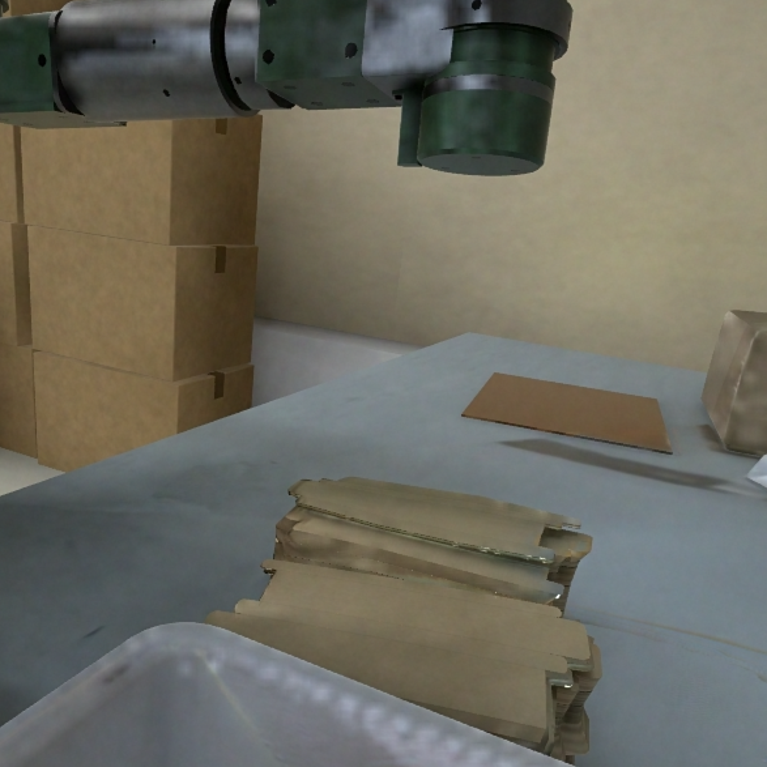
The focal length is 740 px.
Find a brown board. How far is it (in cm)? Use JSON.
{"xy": [617, 427], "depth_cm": 91.8}
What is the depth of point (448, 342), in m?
1.415
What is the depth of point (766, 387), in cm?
84.2
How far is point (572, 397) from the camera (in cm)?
105.3
